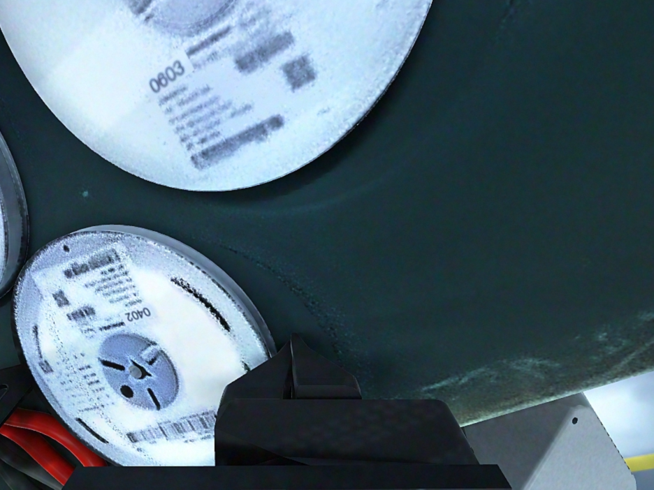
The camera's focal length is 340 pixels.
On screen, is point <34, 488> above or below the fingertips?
In the photo, point <34, 488> is below the fingertips.
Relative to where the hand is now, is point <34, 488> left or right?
left
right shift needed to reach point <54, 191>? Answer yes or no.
No
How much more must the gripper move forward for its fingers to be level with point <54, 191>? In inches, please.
1.1 in more.
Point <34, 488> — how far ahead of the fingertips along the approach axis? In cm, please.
It's 5.8 cm.
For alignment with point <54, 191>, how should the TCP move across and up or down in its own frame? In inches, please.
Go 5.3 in left and 3.1 in up.
